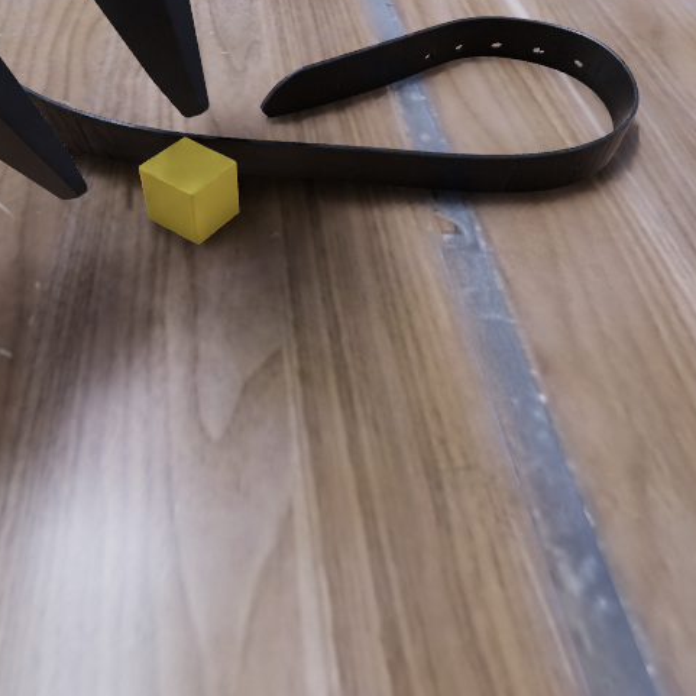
Out of the dark belt at (398, 172) and the spot at (333, 647), the one further from the camera is the dark belt at (398, 172).
Relative to the camera, the spot at (323, 238) sits at a depth of 254 millimeters.
The distance from the camera to the spot at (611, 314) is 242 millimeters.
From the viewpoint, the spot at (622, 262) is farther than the spot at (567, 431) by approximately 55 millimeters.
